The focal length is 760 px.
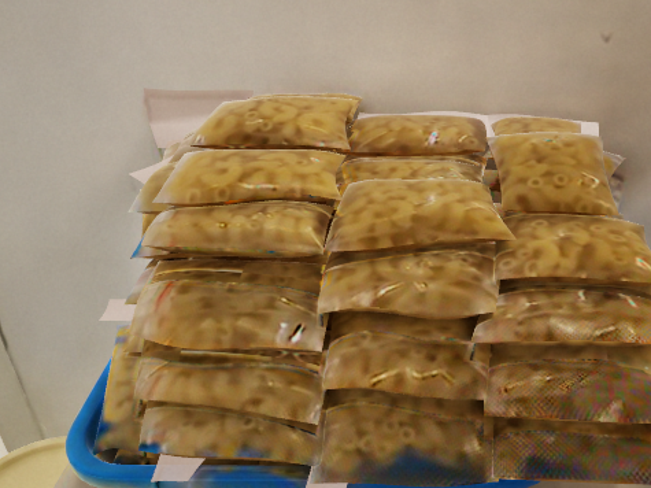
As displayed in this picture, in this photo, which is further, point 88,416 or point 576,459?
point 88,416

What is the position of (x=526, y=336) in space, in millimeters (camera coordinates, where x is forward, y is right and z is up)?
(289, 78, -36)

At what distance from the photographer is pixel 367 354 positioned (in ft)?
1.019

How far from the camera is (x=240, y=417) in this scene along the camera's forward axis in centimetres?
32.2

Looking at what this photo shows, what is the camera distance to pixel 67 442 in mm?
354

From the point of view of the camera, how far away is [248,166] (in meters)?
0.336

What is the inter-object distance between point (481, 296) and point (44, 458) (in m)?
0.401

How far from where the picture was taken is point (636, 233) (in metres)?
0.312

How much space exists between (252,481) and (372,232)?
11.5cm

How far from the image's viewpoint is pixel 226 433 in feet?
1.047

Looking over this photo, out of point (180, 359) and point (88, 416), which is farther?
point (88, 416)

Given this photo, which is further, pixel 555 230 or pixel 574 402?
pixel 555 230

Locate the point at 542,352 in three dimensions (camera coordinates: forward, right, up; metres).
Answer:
(0.301, 0.087, -0.044)

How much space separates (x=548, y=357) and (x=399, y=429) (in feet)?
0.219

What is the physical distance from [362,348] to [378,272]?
0.032 m

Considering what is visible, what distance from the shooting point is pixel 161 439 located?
32.6 centimetres

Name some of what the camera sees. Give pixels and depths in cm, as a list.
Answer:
- pasta packet (621, 248): 29.7 cm

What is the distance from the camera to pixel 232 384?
321 millimetres
